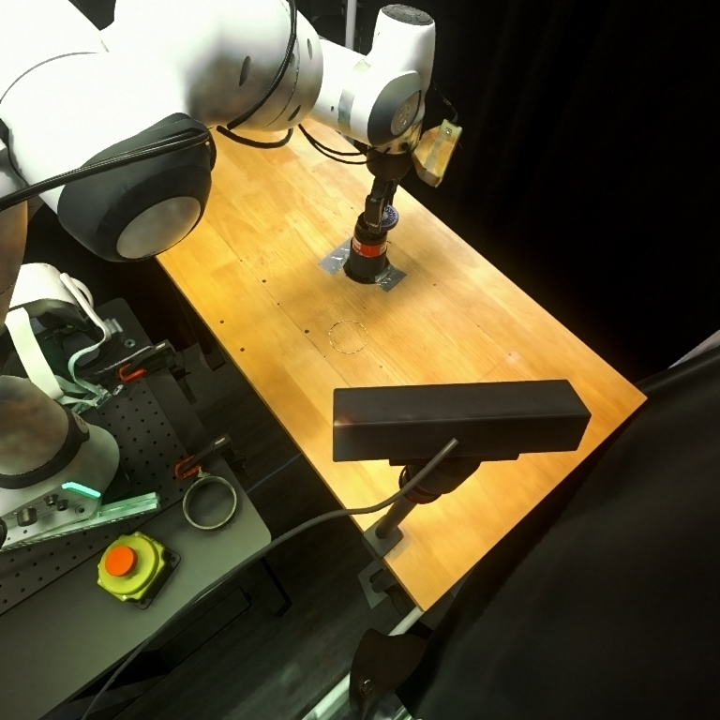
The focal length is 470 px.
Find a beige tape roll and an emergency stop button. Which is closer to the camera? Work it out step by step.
Beige tape roll: pixel (232, 512), depth ≈ 75.8 cm
Emergency stop button: pixel (144, 577), depth ≈ 66.8 cm
Depths: 66.8 < 75.8
Closer: emergency stop button
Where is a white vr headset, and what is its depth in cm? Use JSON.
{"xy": [32, 297], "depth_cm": 71.8}
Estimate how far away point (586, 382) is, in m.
0.928
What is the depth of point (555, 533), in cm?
97.4
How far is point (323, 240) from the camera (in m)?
1.073
